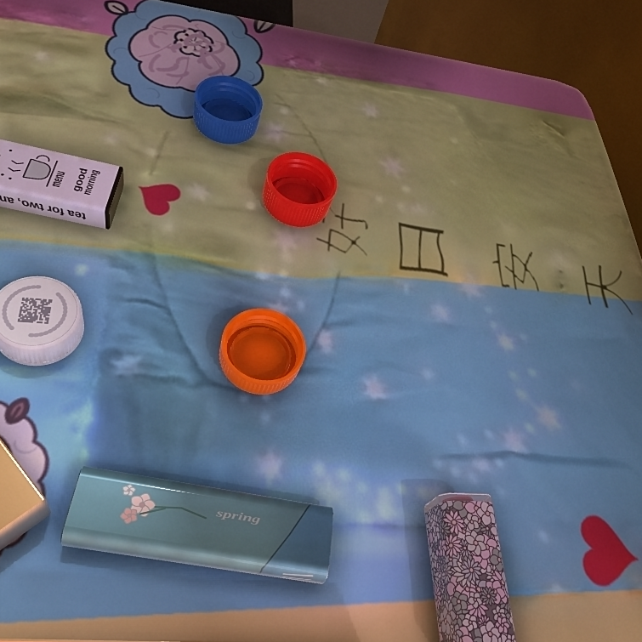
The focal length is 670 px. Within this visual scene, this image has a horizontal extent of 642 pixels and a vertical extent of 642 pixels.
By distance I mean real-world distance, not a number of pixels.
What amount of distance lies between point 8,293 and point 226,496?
10.2cm

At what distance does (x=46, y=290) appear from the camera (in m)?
0.232

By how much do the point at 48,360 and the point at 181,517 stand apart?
0.073 metres

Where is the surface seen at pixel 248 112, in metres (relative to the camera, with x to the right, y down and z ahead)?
(-0.034, -0.097, 0.311)

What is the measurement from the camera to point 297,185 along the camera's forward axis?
29.9cm

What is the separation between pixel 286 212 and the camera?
28.1 cm

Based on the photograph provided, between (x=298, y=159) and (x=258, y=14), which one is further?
(x=258, y=14)

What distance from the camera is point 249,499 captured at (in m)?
0.214

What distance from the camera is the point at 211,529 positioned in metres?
0.206

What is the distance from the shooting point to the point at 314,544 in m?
0.211

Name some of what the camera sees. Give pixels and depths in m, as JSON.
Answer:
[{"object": "red bottle cap", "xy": [310, 191], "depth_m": 0.299}, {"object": "blue bottle cap", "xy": [221, 122], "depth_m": 0.291}, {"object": "lavender rectangular case", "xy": [79, 190], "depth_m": 0.256}, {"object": "teal rectangular case", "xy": [289, 544], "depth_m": 0.210}, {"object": "floral lip balm tube", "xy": [459, 538], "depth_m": 0.214}, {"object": "white bottle cap", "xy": [28, 307], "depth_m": 0.228}]

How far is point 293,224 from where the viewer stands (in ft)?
0.940

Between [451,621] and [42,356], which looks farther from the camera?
[42,356]

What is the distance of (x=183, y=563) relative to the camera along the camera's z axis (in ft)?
0.674

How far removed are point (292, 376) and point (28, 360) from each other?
0.090m

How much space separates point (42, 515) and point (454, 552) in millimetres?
128

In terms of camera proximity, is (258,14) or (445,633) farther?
(258,14)

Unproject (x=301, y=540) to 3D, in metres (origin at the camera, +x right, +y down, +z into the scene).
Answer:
(-0.006, 0.069, 0.211)
